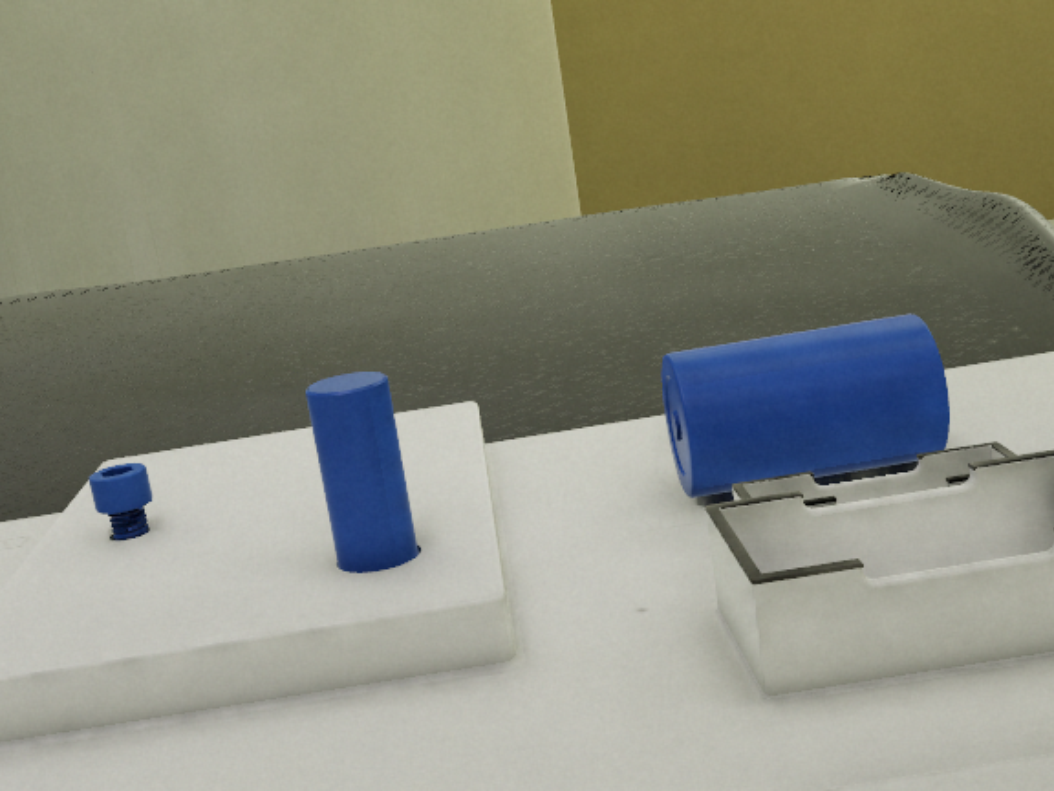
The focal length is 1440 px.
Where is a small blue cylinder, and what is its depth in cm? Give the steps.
Pixel: (129, 484)
Opposite edges: (115, 465), (133, 538)
Size in pixels = sqrt((133 - 115)^2 + (538 - 465)^2) = 75 px
Real size ≈ 1.7 cm
Depth = focal length * real size / size in pixels = 1440 * 1.7 / 75 = 32.6 cm
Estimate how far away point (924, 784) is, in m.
0.18
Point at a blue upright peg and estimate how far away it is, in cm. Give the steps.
Pixel: (368, 515)
Opposite edges: (344, 373), (381, 571)
Size in pixels = sqrt((381 - 344)^2 + (571 - 373)^2) = 201 px
Real size ≈ 3.9 cm
Depth = focal length * real size / size in pixels = 1440 * 3.9 / 201 = 27.9 cm
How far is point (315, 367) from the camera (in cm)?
58.5
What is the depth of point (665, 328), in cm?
54.7
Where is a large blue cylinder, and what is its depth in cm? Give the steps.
Pixel: (732, 434)
Opposite edges: (668, 427), (945, 382)
Size in pixels = sqrt((945 - 668)^2 + (427 - 382)^2) = 281 px
Real size ≈ 6.1 cm
Depth = focal length * real size / size in pixels = 1440 * 6.1 / 281 = 31.3 cm
